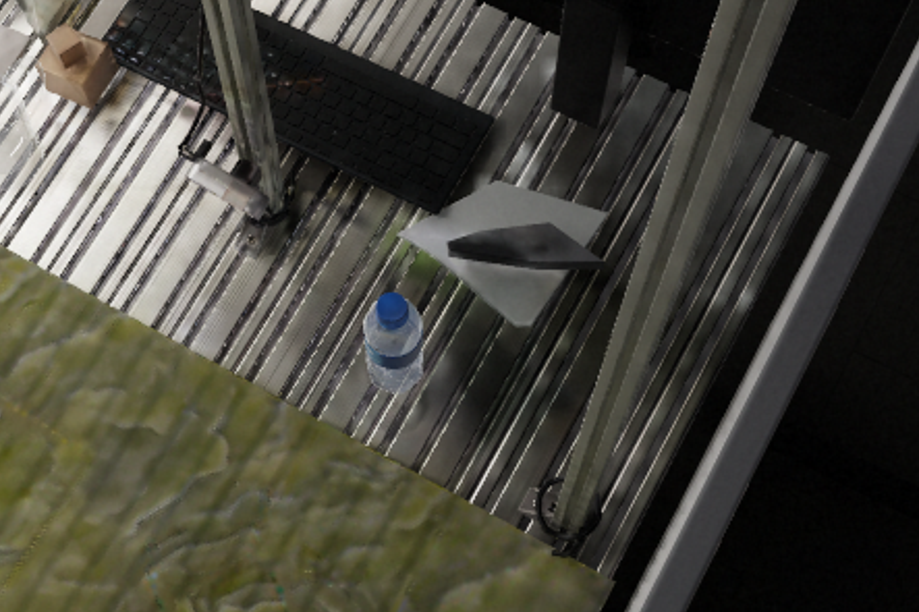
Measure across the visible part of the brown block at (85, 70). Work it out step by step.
True size ≈ 8.1 cm
Edge pixels: (44, 52), (109, 81)
Size in the image = √((109 - 44)² + (81 - 52)²) = 71 px
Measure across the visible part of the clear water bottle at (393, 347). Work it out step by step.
True size ≈ 5.4 cm
Edge pixels: (365, 347), (420, 347)
Size in the image = 420 - 365 = 55 px
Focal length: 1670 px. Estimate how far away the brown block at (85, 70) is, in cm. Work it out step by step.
Depth = focal length · true size / size in the image = 1670 · 8.1 / 71 = 190.5 cm
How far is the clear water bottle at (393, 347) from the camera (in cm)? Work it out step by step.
Depth = focal length · true size / size in the image = 1670 · 5.4 / 55 = 164.0 cm
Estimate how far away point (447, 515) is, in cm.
170.5
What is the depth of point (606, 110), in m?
1.849
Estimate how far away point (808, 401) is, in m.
2.491
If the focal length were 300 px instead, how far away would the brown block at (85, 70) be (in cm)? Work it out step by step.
Depth = focal length · true size / size in the image = 300 · 8.1 / 71 = 34.2 cm
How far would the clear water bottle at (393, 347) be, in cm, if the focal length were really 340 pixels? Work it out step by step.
Depth = focal length · true size / size in the image = 340 · 5.4 / 55 = 33.4 cm
